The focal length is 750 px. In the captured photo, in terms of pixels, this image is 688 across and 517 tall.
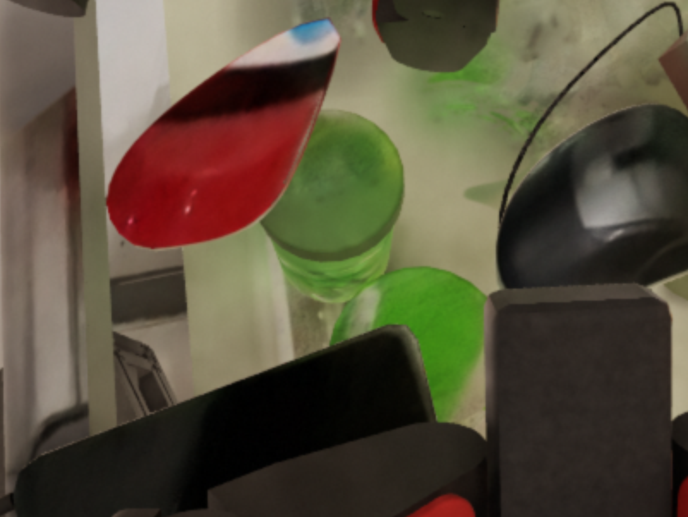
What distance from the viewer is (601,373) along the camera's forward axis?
15.2 centimetres

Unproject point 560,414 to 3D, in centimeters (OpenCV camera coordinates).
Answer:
(4.5, 3.3, 15.4)

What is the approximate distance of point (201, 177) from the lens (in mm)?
378

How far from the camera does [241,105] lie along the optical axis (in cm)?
38.5

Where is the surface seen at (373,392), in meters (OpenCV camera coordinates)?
(0.016, 0.060, 0.352)

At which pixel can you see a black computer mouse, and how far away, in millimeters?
(654, 217), 341 millimeters

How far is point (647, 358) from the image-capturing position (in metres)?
0.150

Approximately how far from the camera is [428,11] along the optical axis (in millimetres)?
201

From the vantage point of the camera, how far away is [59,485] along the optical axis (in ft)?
1.155

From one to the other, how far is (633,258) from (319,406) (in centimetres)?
15.9

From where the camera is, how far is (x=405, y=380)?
0.353m

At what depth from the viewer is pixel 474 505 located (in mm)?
162

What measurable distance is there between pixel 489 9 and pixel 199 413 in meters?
0.232
